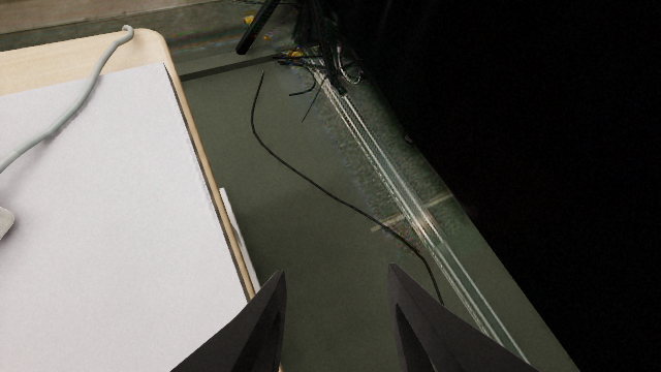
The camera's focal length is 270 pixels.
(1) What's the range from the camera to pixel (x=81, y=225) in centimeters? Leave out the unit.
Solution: 25.1
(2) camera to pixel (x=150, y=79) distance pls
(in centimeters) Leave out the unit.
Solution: 33.0
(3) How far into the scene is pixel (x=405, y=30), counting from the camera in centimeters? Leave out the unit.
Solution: 98.9
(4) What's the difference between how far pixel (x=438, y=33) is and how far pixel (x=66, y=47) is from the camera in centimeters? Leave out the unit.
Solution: 45.3
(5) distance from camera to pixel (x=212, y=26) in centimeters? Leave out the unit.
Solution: 131.9
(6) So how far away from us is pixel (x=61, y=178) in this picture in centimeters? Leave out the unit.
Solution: 26.7
